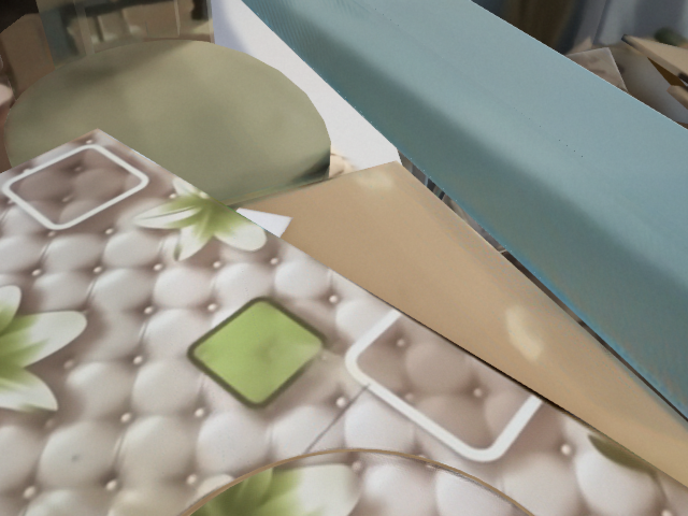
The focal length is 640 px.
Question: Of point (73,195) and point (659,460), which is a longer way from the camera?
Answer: Point (73,195).

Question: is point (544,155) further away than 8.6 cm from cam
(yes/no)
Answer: Yes.

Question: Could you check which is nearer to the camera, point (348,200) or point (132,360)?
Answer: Point (132,360).

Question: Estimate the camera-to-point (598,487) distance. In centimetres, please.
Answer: 33.9 cm.

